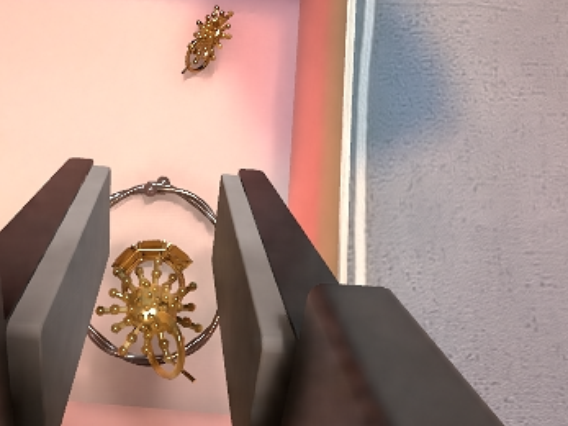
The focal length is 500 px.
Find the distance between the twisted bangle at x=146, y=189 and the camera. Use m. 0.151 meters
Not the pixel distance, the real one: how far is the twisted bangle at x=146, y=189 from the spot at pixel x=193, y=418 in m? 0.070 meters
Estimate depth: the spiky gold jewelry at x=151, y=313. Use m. 0.085 meters
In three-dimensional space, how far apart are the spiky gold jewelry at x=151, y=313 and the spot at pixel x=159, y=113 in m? 0.097 meters
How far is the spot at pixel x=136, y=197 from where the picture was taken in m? 0.157 meters
